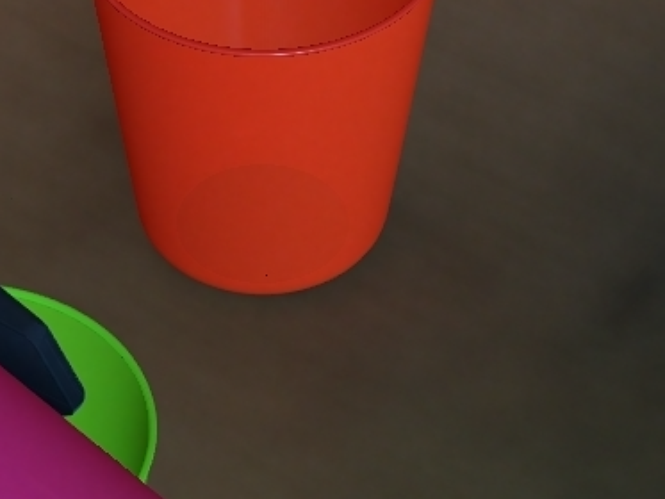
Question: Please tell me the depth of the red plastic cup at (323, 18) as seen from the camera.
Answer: Roughly 87.2cm

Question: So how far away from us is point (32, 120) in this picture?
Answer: Roughly 90.0cm

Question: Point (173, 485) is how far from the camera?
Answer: Roughly 81.8cm

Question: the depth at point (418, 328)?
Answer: Roughly 85.2cm

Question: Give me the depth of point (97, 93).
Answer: Roughly 90.7cm

